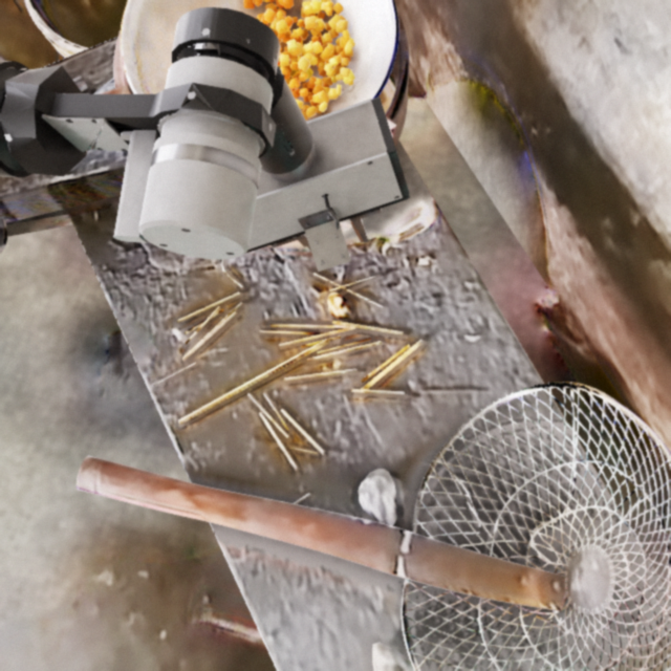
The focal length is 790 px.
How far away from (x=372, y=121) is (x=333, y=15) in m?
0.360

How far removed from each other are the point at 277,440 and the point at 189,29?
517 mm

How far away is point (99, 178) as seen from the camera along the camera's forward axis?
0.857 meters

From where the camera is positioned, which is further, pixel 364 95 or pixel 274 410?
pixel 274 410

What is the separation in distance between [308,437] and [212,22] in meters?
0.520

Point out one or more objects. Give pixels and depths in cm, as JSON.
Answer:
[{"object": "grey stone", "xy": [374, 498], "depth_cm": 80.1}, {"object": "wire mesh skimmer", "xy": [297, 526], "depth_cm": 79.0}, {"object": "loose skewer", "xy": [194, 414], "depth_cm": 85.0}, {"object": "thin wooden sticks", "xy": [298, 325], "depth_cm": 87.6}]

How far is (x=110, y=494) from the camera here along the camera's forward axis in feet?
2.666

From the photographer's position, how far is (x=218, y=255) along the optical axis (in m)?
0.416

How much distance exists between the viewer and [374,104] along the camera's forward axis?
539 mm

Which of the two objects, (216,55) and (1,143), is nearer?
(216,55)

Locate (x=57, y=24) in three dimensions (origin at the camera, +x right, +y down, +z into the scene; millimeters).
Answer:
(-452, -505, 1286)

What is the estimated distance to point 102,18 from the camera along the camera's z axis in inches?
55.68

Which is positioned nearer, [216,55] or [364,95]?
[216,55]

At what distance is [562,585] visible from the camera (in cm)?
75.3

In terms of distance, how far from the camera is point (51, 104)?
0.413 metres

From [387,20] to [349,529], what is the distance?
51.0 centimetres

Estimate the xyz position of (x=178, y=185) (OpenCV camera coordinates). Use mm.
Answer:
(-75, -72, 379)

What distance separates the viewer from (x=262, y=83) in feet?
1.324
